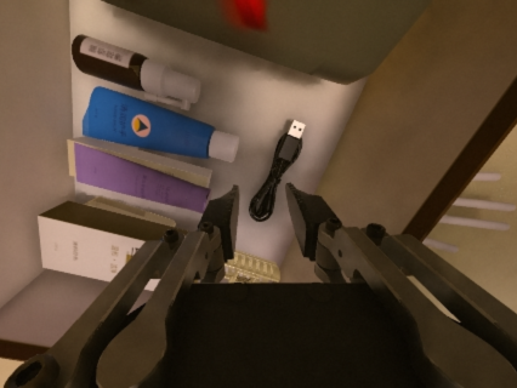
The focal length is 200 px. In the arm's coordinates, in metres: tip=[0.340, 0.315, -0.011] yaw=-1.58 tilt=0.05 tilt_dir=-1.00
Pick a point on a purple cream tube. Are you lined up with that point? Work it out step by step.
Purple cream tube: pixel (136, 177)
Going straight down, the gripper lands at: (256, 168)
Gap right in the picture: about -0.100 m
Gap up in the picture: about 0.009 m (measured in the arm's xy plane; from this camera angle, the point appears below the landing spot)
Picture right, in the arm's axes = (cos(yaw), sin(yaw)) = (cos(-1.58), sin(-1.58)) = (-0.009, -1.000)
Picture up, in the arm's axes = (-sin(yaw), cos(yaw)) = (1.000, -0.009)
Move = gap right * picture right + gap up * picture up = -0.100 * (-0.009, -1.000) + 0.009 * (1.000, -0.009) = (0.010, 0.100) m
Target = tip + move = (0.340, 0.315) + (0.010, 0.100) = (0.350, 0.415) m
Length of the move = sqrt(0.010^2 + 0.100^2) = 0.100 m
Lined up (within 0.02 m)? 0.100 >= 0.02, so no
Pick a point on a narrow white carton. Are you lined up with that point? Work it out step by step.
Narrow white carton: pixel (194, 171)
Going straight down, the gripper lands at: (256, 168)
Gap right in the picture: about -0.057 m
Gap up in the picture: about 0.006 m
Picture right, in the arm's axes = (cos(yaw), sin(yaw)) = (cos(-1.58), sin(-1.58)) = (-0.009, -1.000)
Picture up, in the arm's axes = (-sin(yaw), cos(yaw)) = (1.000, -0.009)
Move = gap right * picture right + gap up * picture up = -0.057 * (-0.009, -1.000) + 0.006 * (1.000, -0.009) = (0.007, 0.057) m
Target = tip + move = (0.340, 0.315) + (0.007, 0.057) = (0.347, 0.372) m
Length of the move = sqrt(0.007^2 + 0.057^2) = 0.057 m
Lined up (within 0.02 m)? 0.057 >= 0.02, so no
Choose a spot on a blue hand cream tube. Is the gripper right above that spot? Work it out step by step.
Blue hand cream tube: pixel (160, 130)
Going straight down, the gripper lands at: (256, 168)
Gap right in the picture: about -0.078 m
Gap up in the picture: about 0.044 m
Picture right, in the arm's axes = (cos(yaw), sin(yaw)) = (cos(-1.58), sin(-1.58)) = (-0.009, -1.000)
Picture up, in the arm's axes = (-sin(yaw), cos(yaw)) = (1.000, -0.009)
Move = gap right * picture right + gap up * picture up = -0.078 * (-0.009, -1.000) + 0.044 * (1.000, -0.009) = (0.045, 0.078) m
Target = tip + move = (0.340, 0.315) + (0.045, 0.078) = (0.385, 0.393) m
Length of the move = sqrt(0.045^2 + 0.078^2) = 0.090 m
Lined up (within 0.02 m)? 0.090 >= 0.02, so no
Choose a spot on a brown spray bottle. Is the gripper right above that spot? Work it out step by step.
Brown spray bottle: pixel (113, 56)
Going straight down, the gripper lands at: (256, 168)
Gap right in the picture: about -0.101 m
Gap up in the picture: about 0.096 m
Picture right, in the arm's axes = (cos(yaw), sin(yaw)) = (cos(-1.58), sin(-1.58)) = (-0.009, -1.000)
Picture up, in the arm's axes = (-sin(yaw), cos(yaw)) = (1.000, -0.009)
Move = gap right * picture right + gap up * picture up = -0.101 * (-0.009, -1.000) + 0.096 * (1.000, -0.009) = (0.097, 0.100) m
Target = tip + move = (0.340, 0.315) + (0.097, 0.100) = (0.437, 0.415) m
Length of the move = sqrt(0.097^2 + 0.100^2) = 0.139 m
Lined up (within 0.02 m)? 0.139 >= 0.02, so no
